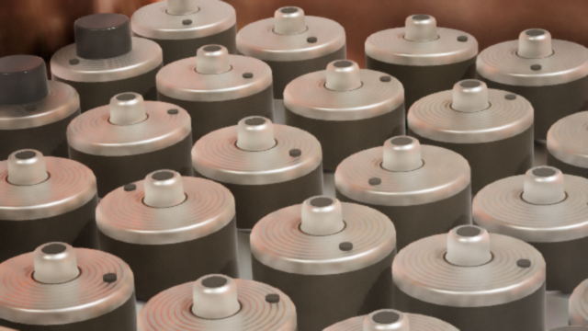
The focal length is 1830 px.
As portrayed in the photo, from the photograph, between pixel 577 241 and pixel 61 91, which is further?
pixel 61 91

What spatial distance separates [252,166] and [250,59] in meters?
0.085

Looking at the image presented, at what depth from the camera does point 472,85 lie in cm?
48.9

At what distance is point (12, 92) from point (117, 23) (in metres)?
0.050

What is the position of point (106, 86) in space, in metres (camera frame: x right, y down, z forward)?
(-0.056, -0.023, 0.540)

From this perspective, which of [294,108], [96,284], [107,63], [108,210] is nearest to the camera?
[96,284]

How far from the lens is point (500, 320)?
0.393 m

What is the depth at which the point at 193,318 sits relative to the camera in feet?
1.257

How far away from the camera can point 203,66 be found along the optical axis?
52.8 cm

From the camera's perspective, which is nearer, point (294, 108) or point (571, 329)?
point (571, 329)

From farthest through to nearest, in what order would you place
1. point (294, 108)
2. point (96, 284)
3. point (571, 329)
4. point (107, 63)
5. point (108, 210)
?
point (107, 63) > point (294, 108) > point (108, 210) > point (96, 284) > point (571, 329)

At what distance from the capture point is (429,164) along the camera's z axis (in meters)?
0.456

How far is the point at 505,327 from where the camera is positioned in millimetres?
394

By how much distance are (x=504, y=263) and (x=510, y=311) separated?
13 mm

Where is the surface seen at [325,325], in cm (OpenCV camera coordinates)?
(0.7, 3.6, 41.5)

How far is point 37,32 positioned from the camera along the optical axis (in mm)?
554

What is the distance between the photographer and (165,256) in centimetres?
43.1

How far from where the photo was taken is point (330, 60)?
55.4 cm

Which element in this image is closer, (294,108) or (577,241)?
(577,241)

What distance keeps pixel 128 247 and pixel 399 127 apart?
10.8 cm

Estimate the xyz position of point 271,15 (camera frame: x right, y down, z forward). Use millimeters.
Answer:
(-7, -50, 603)

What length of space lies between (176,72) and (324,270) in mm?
139
